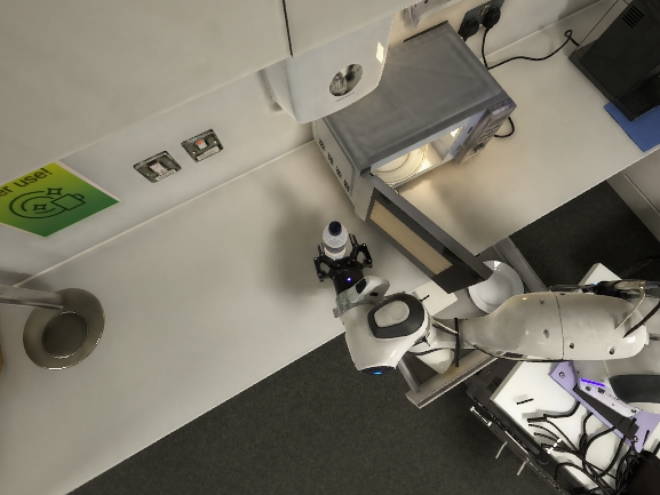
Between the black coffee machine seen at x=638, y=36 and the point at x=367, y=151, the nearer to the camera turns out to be the point at x=367, y=151.
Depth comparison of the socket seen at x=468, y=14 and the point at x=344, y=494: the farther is the point at x=344, y=494.
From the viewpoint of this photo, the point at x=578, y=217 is 192.8 centimeters away.
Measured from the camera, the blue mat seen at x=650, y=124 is 105.9 centimeters away.
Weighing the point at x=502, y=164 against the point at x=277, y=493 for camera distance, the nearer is the point at x=502, y=164.
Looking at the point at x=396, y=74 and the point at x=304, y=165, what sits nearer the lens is the point at x=396, y=74.
